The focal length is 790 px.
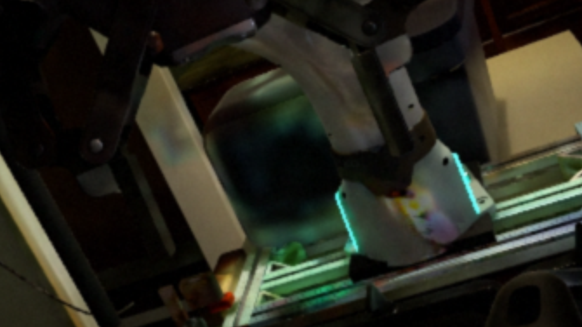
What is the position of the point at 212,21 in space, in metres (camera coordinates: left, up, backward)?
(0.026, 0.048, -0.266)

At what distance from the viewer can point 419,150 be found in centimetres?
86.1

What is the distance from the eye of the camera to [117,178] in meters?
0.266

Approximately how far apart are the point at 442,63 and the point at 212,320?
44.2 cm

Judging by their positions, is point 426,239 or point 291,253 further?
point 291,253

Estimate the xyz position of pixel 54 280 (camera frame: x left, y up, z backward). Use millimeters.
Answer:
(430, -213, -1441)

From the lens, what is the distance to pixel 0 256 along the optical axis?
4.430 ft

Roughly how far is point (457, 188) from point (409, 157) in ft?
0.257

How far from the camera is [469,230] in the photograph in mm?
888

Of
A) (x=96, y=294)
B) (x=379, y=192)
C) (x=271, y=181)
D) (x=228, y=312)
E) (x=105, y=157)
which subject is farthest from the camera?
(x=96, y=294)

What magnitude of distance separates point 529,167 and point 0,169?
2.957ft

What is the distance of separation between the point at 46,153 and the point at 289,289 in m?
0.753

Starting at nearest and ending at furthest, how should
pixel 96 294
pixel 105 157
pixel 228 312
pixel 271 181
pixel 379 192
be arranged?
pixel 105 157
pixel 379 192
pixel 228 312
pixel 271 181
pixel 96 294

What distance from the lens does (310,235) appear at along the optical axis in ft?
3.580

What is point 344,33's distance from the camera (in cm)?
26.6

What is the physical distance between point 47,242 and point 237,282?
53.2cm

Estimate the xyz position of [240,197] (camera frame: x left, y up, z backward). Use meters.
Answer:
(0.069, -0.046, -1.080)

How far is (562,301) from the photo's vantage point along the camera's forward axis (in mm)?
218

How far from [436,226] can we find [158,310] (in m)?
0.480

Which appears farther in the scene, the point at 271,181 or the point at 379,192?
the point at 271,181

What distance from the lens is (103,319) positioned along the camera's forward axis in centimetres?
115.5

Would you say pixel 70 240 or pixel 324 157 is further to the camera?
pixel 70 240

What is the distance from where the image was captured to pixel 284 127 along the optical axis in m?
1.029
